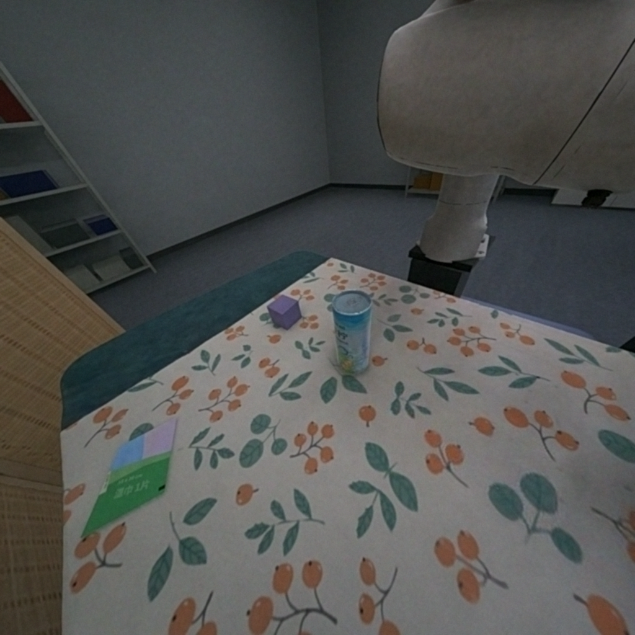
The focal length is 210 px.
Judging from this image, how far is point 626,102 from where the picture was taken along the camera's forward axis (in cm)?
9.9

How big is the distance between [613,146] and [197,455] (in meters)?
0.48

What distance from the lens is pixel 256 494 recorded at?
26.2 centimetres

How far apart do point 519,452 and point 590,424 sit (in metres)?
0.11

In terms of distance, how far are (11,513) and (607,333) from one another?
8.033 feet

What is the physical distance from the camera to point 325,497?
9.90 inches

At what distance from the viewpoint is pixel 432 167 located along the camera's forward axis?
17.2 centimetres

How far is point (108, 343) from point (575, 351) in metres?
0.97

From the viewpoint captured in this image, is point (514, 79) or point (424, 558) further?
point (424, 558)

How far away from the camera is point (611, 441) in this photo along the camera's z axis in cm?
25.5

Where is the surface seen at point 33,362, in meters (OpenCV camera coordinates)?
(-0.825, 0.131, 0.602)

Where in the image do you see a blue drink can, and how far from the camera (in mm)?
(348, 337), 301 mm

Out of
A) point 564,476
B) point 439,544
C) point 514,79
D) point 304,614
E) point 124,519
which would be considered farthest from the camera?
point 124,519

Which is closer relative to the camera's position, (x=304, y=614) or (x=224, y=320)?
(x=304, y=614)

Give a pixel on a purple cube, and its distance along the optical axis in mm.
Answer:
(283, 306), 455 mm

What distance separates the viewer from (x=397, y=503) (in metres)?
0.24

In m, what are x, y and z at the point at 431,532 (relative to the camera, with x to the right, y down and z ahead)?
(0.121, 0.228, 0.220)

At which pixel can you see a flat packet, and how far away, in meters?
(136, 485), 0.283 meters

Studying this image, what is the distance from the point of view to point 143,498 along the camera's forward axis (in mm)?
273

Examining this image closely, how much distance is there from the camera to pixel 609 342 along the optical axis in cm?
112.5
